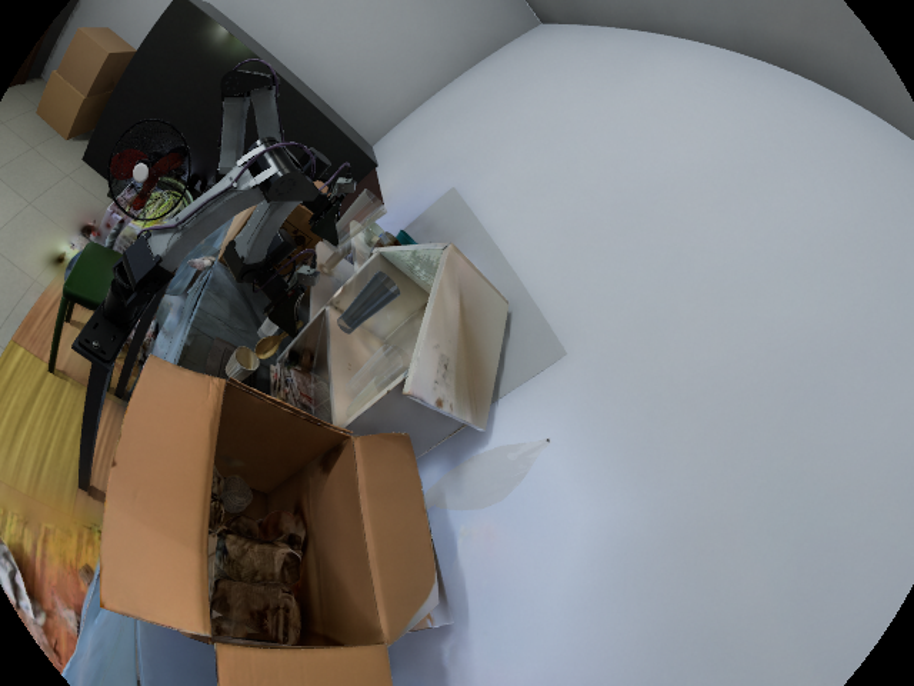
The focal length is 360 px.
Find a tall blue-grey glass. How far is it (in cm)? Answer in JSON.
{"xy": [360, 313], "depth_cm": 86.4}
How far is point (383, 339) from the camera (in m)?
1.05
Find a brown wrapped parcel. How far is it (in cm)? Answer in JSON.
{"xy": [269, 618], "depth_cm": 40.3}
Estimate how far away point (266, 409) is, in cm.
49.6
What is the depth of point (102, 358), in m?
0.35
